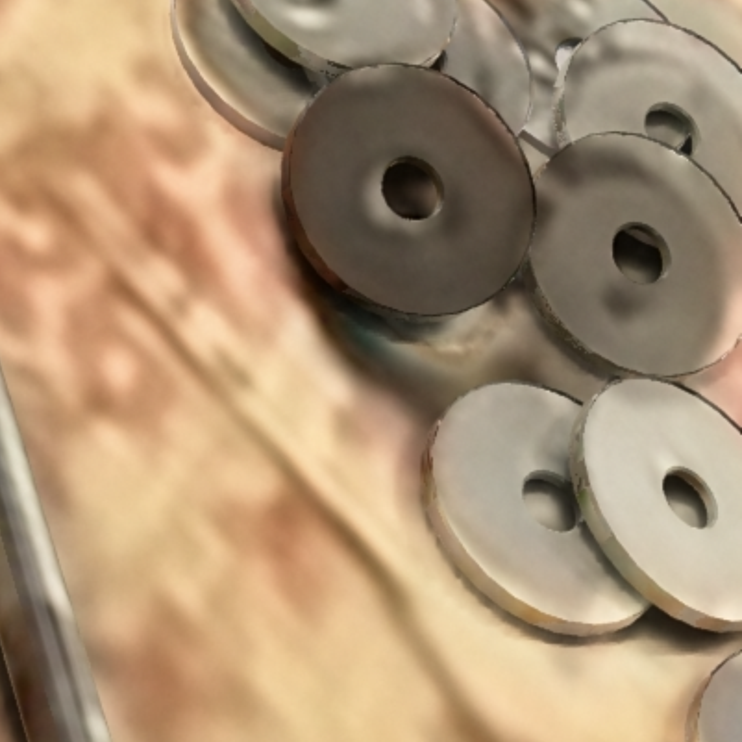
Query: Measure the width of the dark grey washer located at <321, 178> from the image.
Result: 1.1 in
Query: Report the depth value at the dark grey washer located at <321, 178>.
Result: 14.1 in
